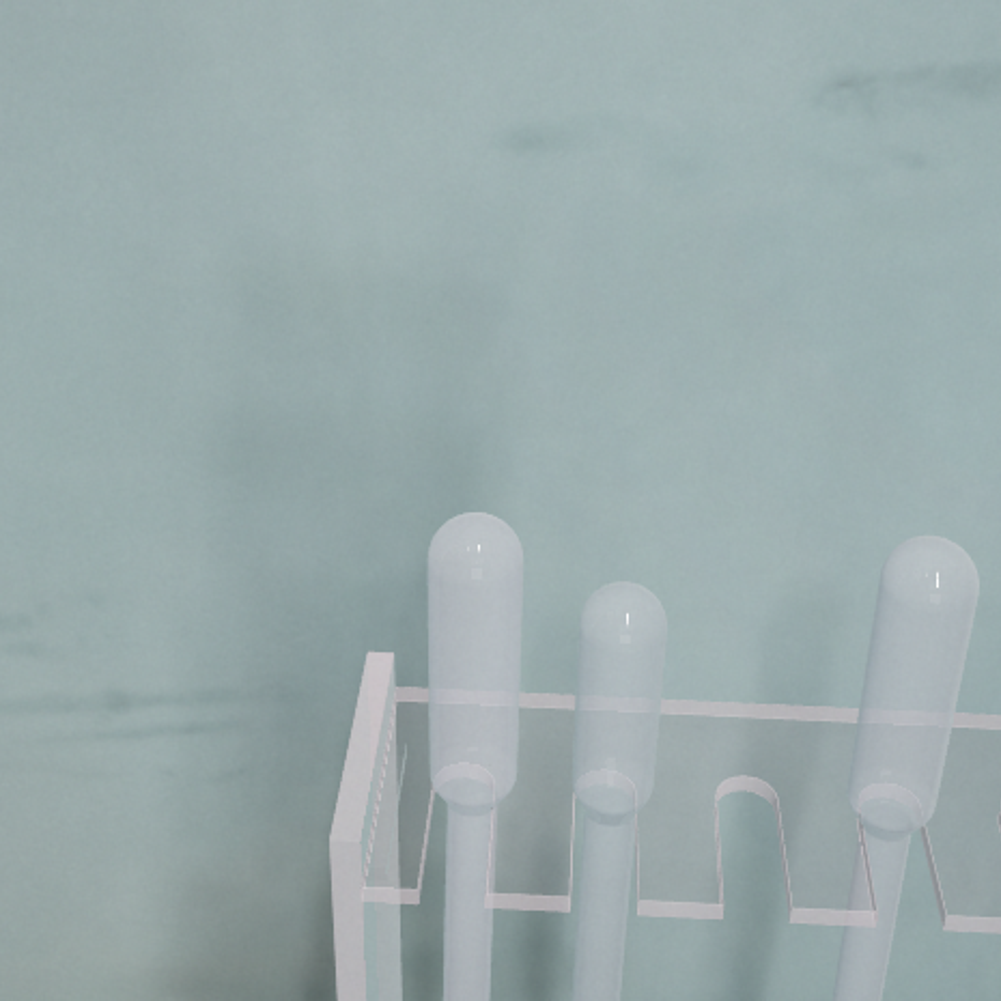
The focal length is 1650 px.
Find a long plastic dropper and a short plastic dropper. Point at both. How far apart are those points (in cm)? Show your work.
Long plastic dropper: at (463, 769), depth ~ 26.1 cm
Short plastic dropper: at (621, 709), depth ~ 25.3 cm
Offset across the image ~ 2.7 cm
Depth offset = 26.1 - 25.3 = 0.8 cm
Straight-line distance = sqrt(offset across the image**2 + depth offset**2) = sqrt(2.7**2 + 0.8**2) = 2.8 cm
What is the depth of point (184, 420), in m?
0.287
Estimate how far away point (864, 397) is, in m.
0.291
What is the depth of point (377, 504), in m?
0.298
